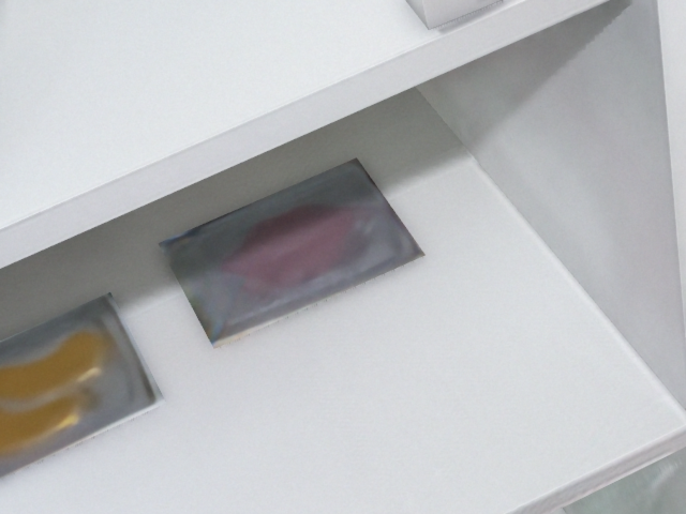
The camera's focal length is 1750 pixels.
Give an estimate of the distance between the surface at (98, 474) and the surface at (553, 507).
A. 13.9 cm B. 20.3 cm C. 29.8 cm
B.
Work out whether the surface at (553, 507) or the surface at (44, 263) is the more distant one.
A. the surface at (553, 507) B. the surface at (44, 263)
B.
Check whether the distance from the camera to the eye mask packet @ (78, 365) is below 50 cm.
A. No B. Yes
A.
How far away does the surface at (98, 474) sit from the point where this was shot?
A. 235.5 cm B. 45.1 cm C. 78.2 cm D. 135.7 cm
C.
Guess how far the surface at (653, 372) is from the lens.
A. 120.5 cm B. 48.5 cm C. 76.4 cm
C.
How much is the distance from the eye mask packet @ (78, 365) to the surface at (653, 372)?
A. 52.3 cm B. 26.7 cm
B.
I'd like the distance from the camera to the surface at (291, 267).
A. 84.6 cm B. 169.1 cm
A.
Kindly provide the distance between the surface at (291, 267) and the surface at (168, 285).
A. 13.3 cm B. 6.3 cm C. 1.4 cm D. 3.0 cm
B.
